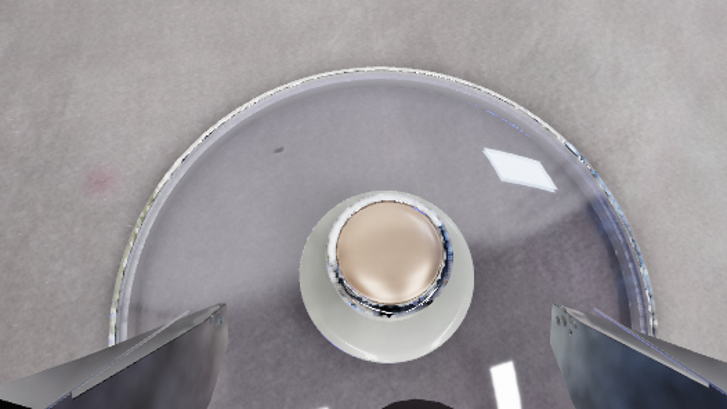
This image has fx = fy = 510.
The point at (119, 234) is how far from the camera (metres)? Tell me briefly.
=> 0.252m, roughly.
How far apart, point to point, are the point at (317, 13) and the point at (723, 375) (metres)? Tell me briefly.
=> roughly 0.279m
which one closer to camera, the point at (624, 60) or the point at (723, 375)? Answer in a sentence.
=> I'd say the point at (723, 375).
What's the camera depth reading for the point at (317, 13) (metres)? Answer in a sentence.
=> The point at (317, 13) sits about 0.304m away.
